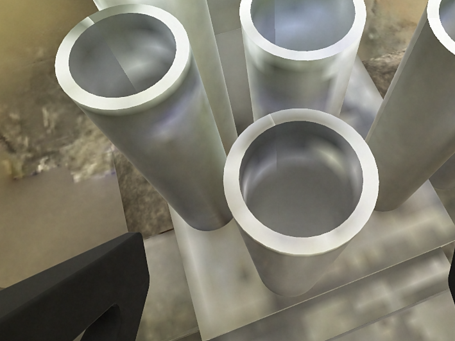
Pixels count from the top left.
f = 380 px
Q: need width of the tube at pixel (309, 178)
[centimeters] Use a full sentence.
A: Side to side, the width of the tube at pixel (309, 178) is about 4.3 centimeters.
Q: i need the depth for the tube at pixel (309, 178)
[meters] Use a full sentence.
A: Looking through the camera, the tube at pixel (309, 178) is about 0.156 meters away.
